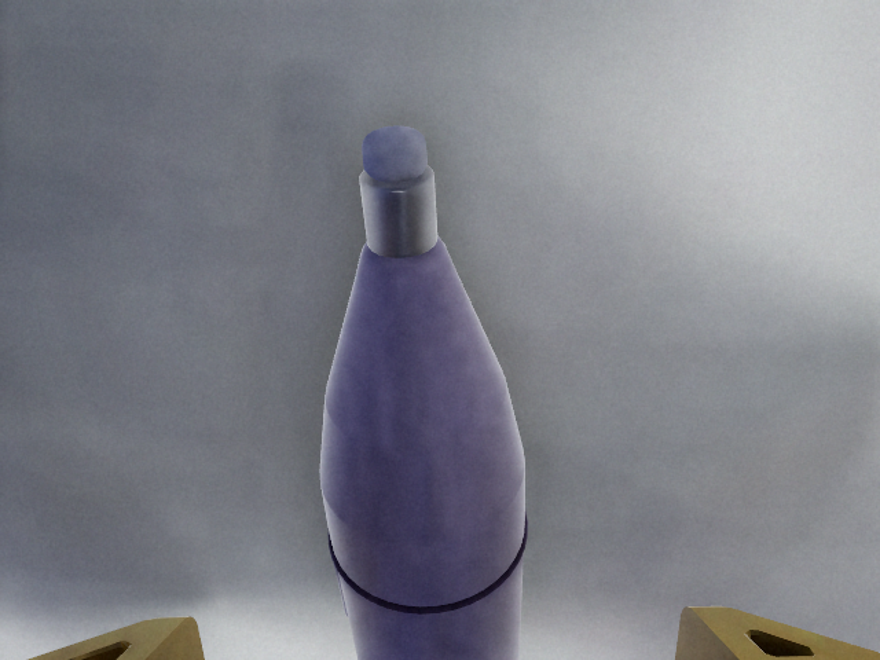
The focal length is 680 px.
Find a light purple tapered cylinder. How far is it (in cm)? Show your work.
Position in the image: (440, 532)
Edge pixels: (326, 392), (508, 392)
Span in pixels = 508 - 326 = 182 px
Actual span ≈ 1.7 cm
Distance from the camera = focal length * actual span / span in pixels = 680 * 1.7 / 182 = 6.4 cm
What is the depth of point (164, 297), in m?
0.072
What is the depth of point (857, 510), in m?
0.095
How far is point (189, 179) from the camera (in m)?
0.064
